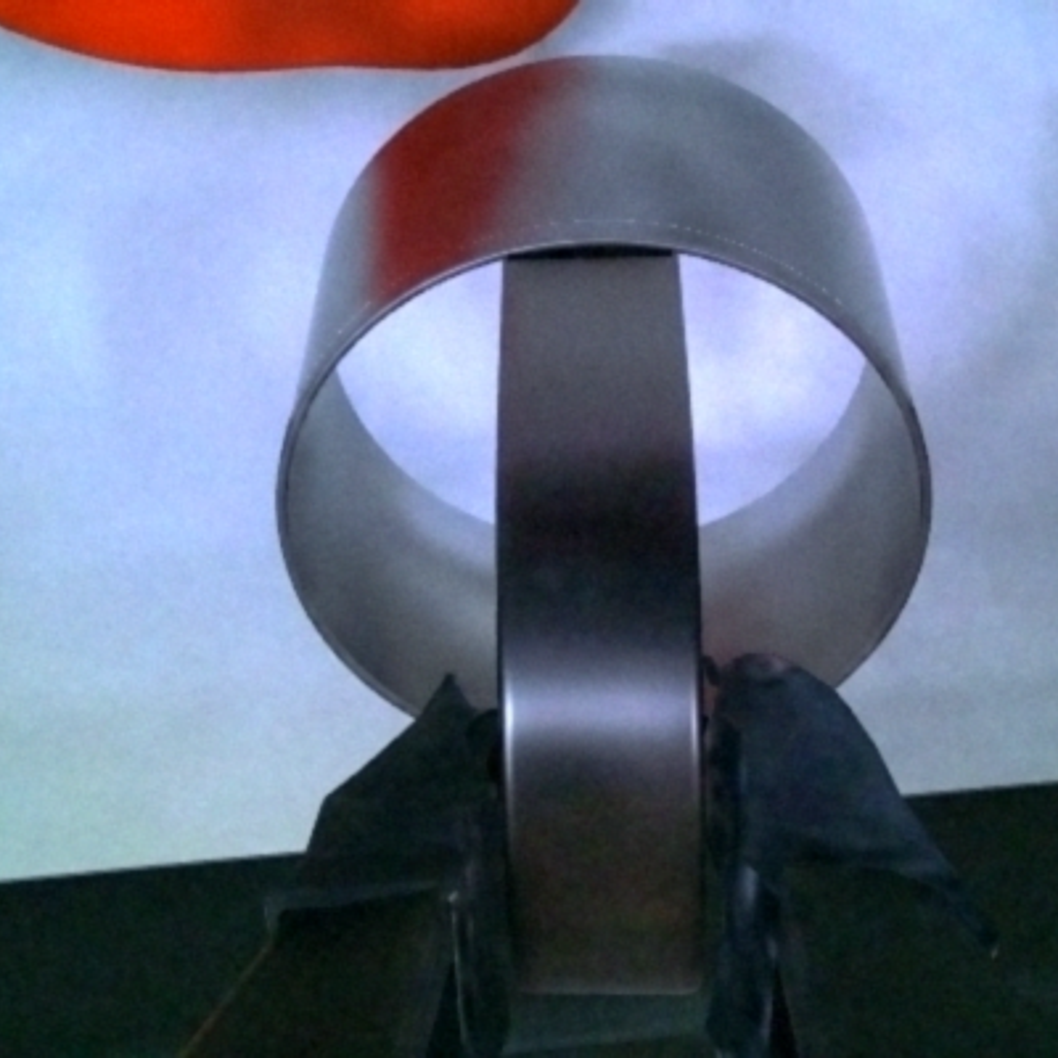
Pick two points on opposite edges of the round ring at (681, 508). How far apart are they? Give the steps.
Physical span ≈ 5.7 cm
Edges: (302, 605), (925, 447)
Span in pixels = √((925 − 302)² + (605 − 447)²) = 643 px
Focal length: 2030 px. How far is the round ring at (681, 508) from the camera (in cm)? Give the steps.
Depth = focal length × physical span ÷ span in pixels = 2030 × 5.7 ÷ 643 = 18.0 cm
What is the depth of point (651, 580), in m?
0.134
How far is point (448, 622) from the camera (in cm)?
19.7
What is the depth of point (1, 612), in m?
0.279
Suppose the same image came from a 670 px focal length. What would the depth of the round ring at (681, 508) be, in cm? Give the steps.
Depth = focal length × physical span ÷ span in pixels = 670 × 5.7 ÷ 643 = 5.9 cm
